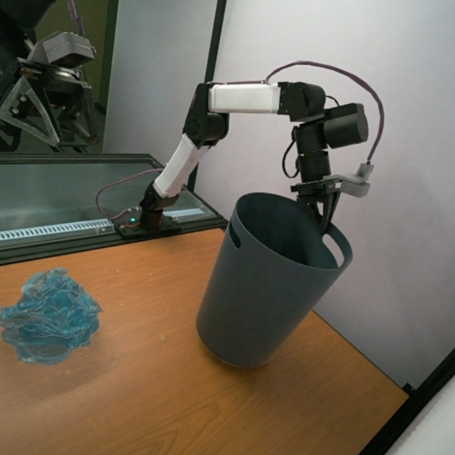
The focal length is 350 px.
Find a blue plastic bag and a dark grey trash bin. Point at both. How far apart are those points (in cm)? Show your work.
Blue plastic bag: at (46, 301), depth: about 59.1 cm
Dark grey trash bin: at (280, 283), depth: about 55.5 cm
Gap across the image: about 38.8 cm
Depth gap = 59.1 - 55.5 = 3.6 cm
Total distance = sqrt(gap across the image^2 + depth gap^2) = sqrt(38.8^2 + 3.6^2) = 39.0 cm
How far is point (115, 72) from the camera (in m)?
1.73
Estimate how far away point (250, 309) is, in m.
0.60
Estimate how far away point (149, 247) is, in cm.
99.7
